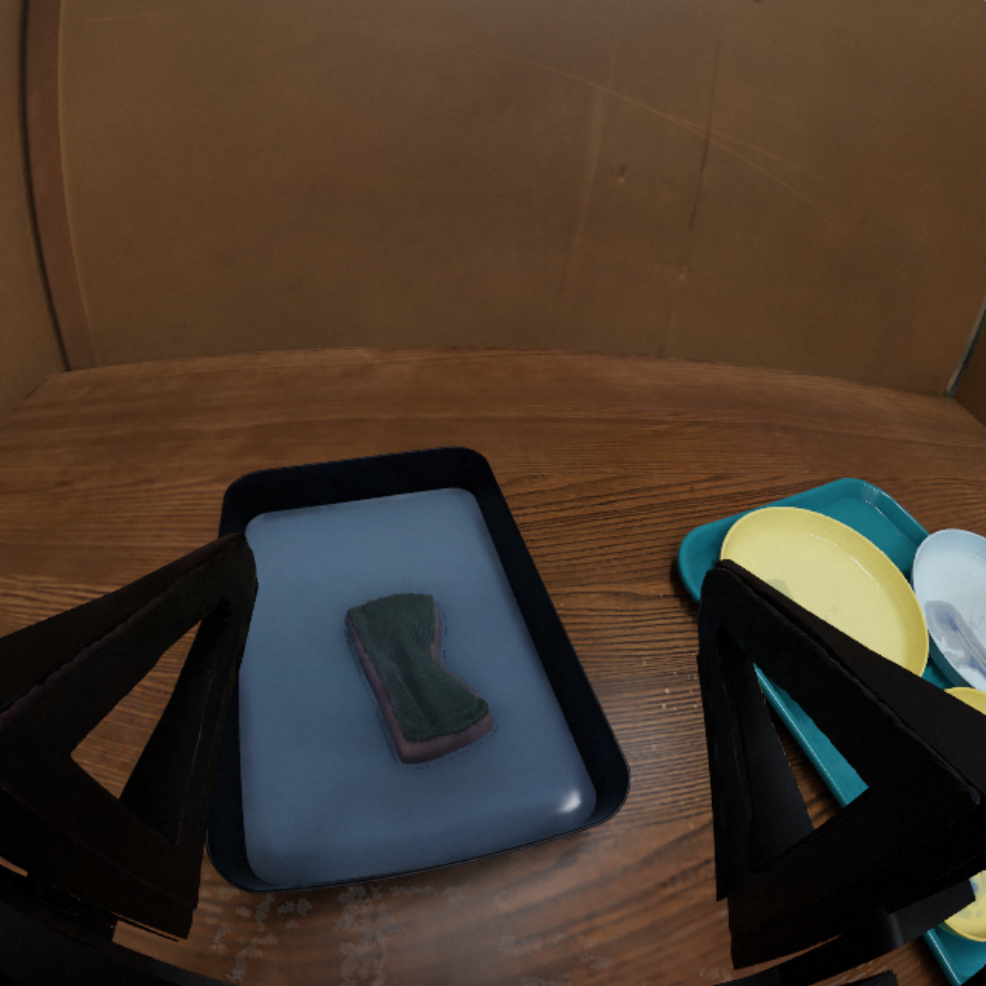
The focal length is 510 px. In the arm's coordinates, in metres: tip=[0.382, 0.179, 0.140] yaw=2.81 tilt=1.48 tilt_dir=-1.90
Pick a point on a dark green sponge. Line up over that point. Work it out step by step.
Dark green sponge: at (418, 677)
Spot straight below the gripper: (459, 808)
Offset right in the picture ≈ -0.024 m
Offset up in the picture ≈ 0.061 m
Picture right, in the arm's axes = (cos(yaw), sin(yaw)) = (cos(2.81), sin(2.81)) = (-0.946, 0.326)
Picture up, in the arm's axes = (-sin(yaw), cos(yaw)) = (-0.326, -0.946)
Move = offset right × picture right + offset up × picture up = -0.024 × (-0.946, 0.326) + 0.061 × (-0.326, -0.946) = (0.003, -0.066) m
New position = tip + move = (0.382, 0.179) + (0.003, -0.066) = (0.385, 0.113) m
Length of the move = √(0.003² + (-0.066)²) = 0.066 m
Lined up to begin with (within 0.02 m)? 0.066 ≥ 0.02, so no
